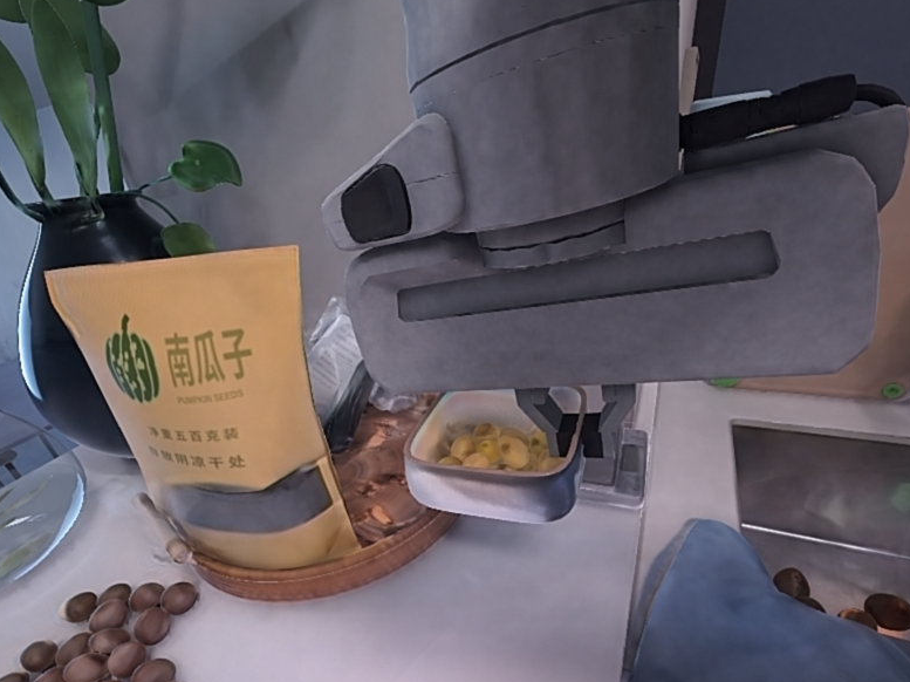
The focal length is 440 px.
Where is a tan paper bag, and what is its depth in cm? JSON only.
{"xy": [217, 396], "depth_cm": 26.3}
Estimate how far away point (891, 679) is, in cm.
34.9
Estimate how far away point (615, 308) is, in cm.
16.9
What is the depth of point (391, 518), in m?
0.383
